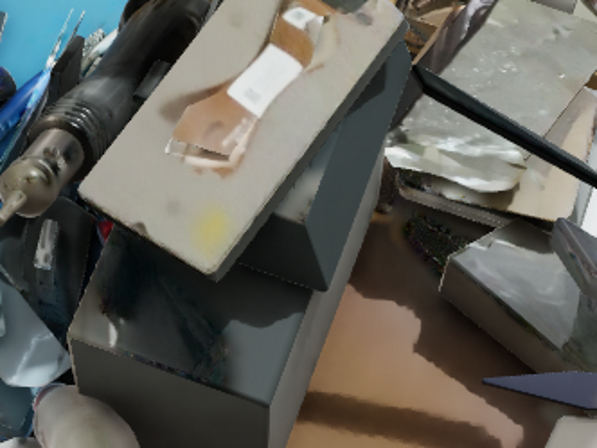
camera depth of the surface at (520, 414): 956 millimetres
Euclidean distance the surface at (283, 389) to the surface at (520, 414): 164 millimetres
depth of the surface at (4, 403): 947 millimetres
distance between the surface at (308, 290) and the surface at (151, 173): 90 millimetres
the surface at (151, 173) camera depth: 814 millimetres
